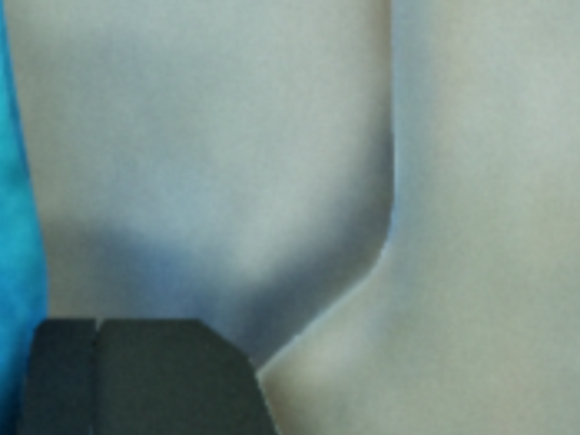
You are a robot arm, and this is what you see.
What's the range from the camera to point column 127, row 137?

16.5 cm.

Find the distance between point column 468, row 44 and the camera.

Maybe 12.4 cm.

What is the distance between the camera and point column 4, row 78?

Maybe 14.4 cm.

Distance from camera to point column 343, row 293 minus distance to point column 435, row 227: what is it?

About 2.4 cm further away.

